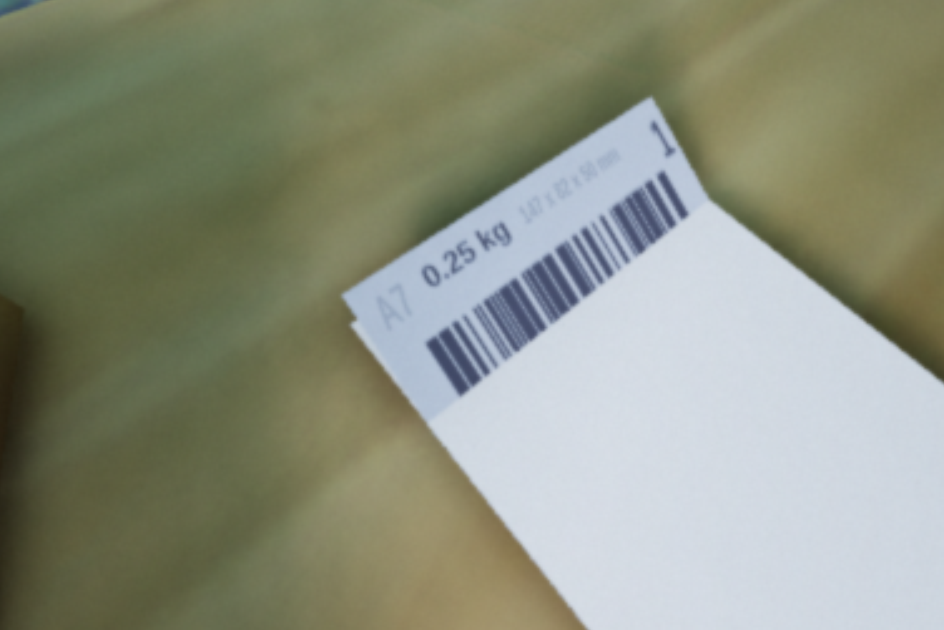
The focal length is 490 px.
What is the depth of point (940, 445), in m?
0.08
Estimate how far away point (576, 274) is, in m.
0.09
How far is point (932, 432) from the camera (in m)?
0.08
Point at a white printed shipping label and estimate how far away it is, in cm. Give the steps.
Position in the image: (463, 322)
Edges: (496, 196), (571, 308)
Span in the image = sqrt((571 - 496)^2 + (308 - 196)^2) = 135 px
Real span ≈ 2.5 cm
Depth = focal length * real span / span in the image = 490 * 2.5 / 135 = 9.1 cm
